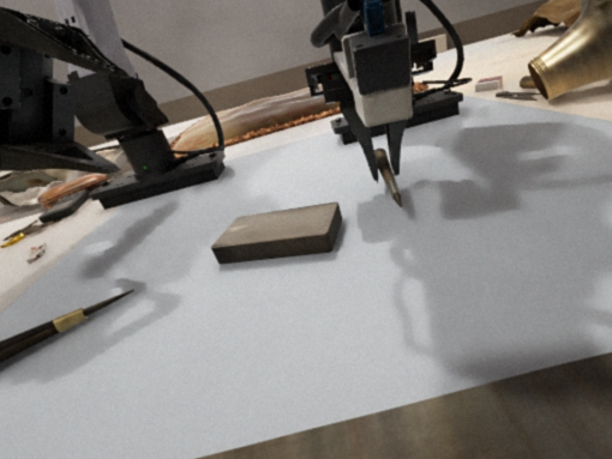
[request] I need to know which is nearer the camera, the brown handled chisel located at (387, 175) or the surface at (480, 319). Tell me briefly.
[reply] The surface at (480, 319), by the look of it.
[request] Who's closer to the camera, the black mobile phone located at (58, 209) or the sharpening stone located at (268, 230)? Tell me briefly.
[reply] The sharpening stone is closest.
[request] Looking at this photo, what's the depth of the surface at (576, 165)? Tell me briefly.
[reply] 0.248 m.
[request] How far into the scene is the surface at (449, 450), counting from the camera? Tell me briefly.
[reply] Approximately 0.112 m.
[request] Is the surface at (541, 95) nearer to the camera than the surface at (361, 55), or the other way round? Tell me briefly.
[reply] Going with the surface at (361, 55).
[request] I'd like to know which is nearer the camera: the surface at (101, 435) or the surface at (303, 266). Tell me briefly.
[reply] That's the surface at (101, 435).
